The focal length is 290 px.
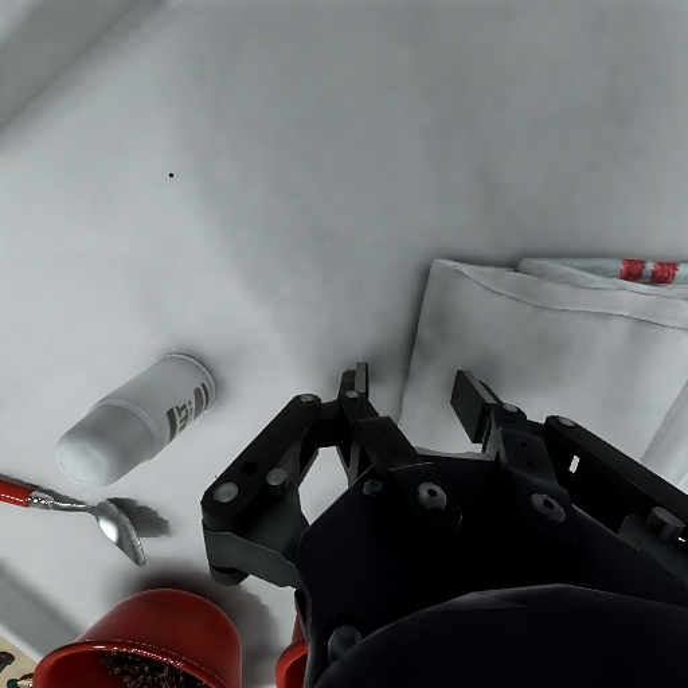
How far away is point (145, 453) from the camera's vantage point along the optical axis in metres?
0.131

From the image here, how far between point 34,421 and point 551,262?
342mm

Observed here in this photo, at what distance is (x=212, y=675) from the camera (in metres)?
0.198

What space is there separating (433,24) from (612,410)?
0.675 ft

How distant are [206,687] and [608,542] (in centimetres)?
37.4

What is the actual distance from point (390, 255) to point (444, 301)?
36mm

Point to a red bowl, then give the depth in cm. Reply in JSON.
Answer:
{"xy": [190, 622], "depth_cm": 22.0}

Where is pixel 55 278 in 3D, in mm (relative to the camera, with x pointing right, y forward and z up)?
(-169, 167, 38)

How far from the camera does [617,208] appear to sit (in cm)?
13.4

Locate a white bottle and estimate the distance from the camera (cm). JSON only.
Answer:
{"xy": [105, 444], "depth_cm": 11.5}

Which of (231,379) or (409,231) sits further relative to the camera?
(231,379)

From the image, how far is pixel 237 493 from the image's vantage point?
0.070 meters

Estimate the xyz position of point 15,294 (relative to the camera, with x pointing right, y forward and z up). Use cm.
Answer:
(-19.9, 17.3, 3.0)

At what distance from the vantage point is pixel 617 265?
0.137 meters

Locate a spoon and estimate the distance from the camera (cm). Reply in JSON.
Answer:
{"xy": [135, 551], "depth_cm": 21.7}

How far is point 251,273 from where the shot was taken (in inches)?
6.19

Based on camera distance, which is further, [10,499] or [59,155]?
[10,499]

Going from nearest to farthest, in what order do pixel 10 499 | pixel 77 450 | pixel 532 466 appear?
pixel 532 466, pixel 77 450, pixel 10 499

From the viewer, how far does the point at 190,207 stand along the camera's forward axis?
149mm

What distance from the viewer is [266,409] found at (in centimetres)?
18.5
